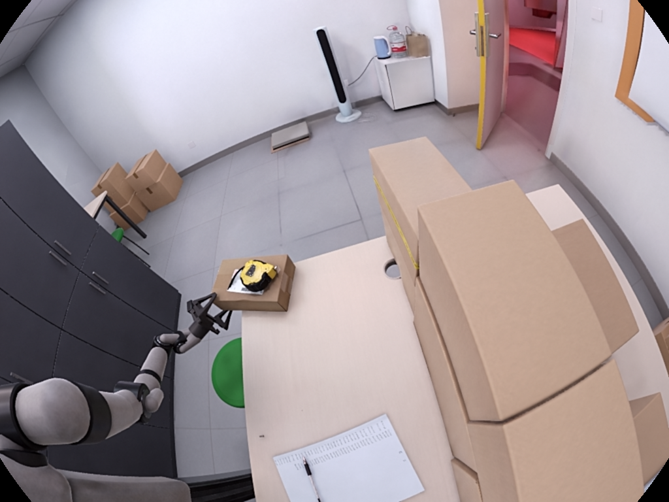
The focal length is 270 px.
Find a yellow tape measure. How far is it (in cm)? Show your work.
Position in the image: (264, 273)
Edge pixels: (252, 292), (255, 259)
Size in the image = √((255 - 252)² + (292 - 259)²) = 33 px
Real size ≈ 9.4 cm
Distance = focal length × real size / size in the image = 270 × 9.4 / 33 = 76.9 cm
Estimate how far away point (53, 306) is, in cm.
77.0
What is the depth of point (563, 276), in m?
0.22
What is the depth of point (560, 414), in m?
0.15
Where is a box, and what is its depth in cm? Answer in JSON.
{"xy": [515, 270], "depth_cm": 24.2}
